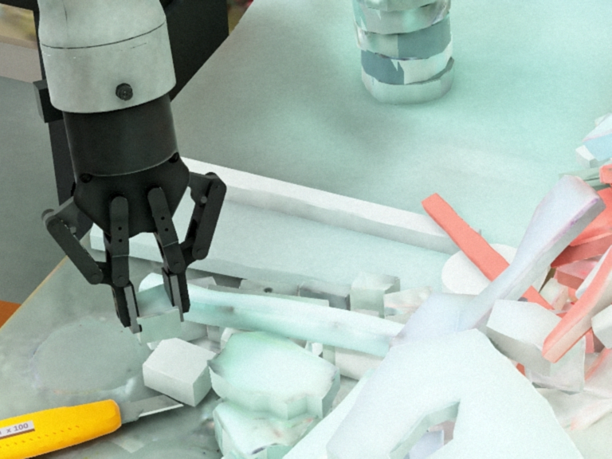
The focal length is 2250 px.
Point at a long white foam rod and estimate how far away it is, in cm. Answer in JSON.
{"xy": [326, 320], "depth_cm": 166.6}
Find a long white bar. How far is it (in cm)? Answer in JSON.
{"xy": [369, 224], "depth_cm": 183.0}
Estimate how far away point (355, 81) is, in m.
2.022
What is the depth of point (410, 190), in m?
1.885
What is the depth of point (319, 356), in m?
1.747
